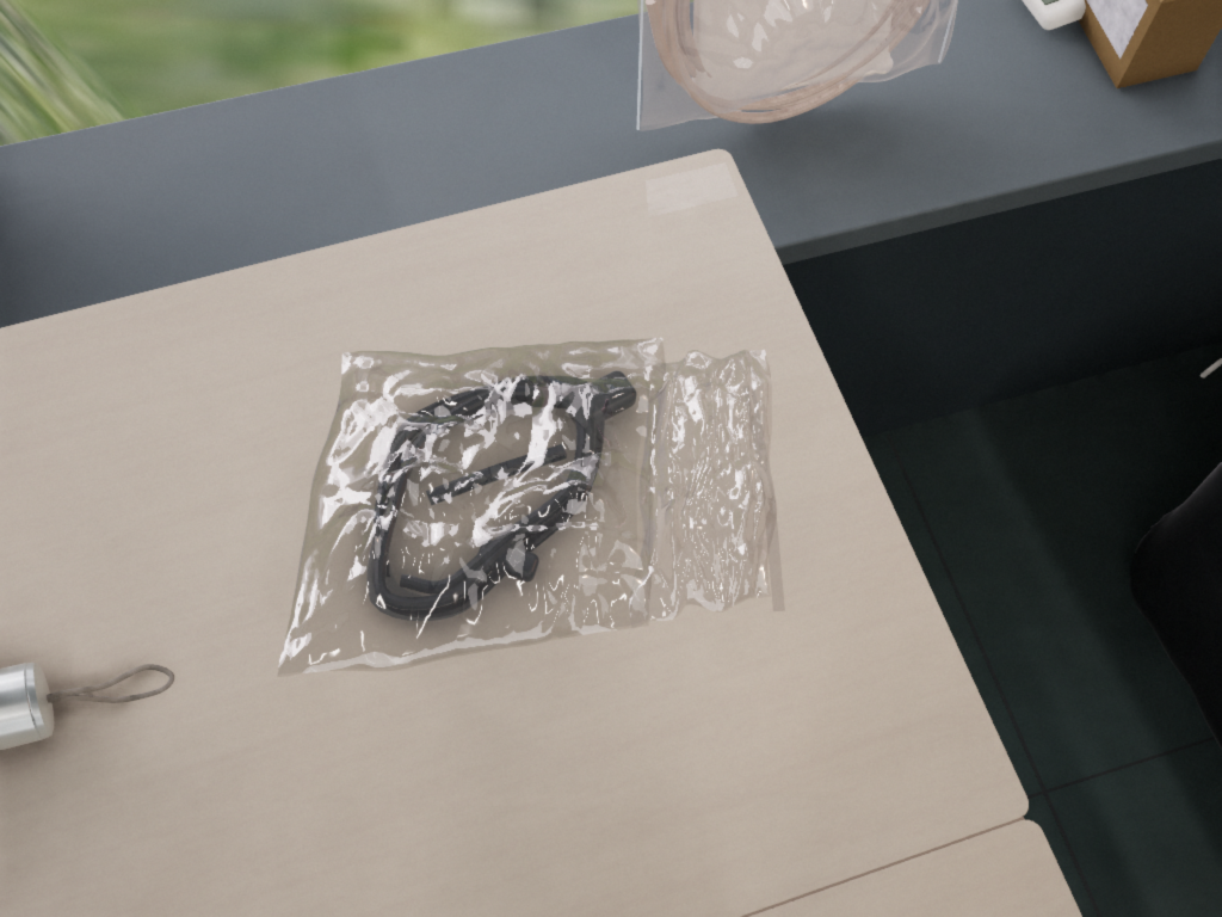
The maximum extent of the clear plastic bag @ column 526, row 465 is roughly 229 millimeters.
